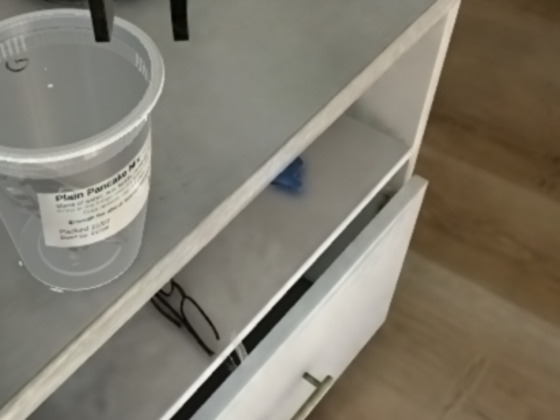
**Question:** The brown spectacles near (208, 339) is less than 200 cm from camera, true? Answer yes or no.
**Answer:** yes

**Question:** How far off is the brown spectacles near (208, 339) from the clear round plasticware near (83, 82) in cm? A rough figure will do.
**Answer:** 33

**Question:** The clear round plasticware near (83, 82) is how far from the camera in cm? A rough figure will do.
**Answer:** 37

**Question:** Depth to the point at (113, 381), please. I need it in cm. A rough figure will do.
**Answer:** 63

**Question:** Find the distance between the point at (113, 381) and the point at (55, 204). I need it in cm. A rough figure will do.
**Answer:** 31

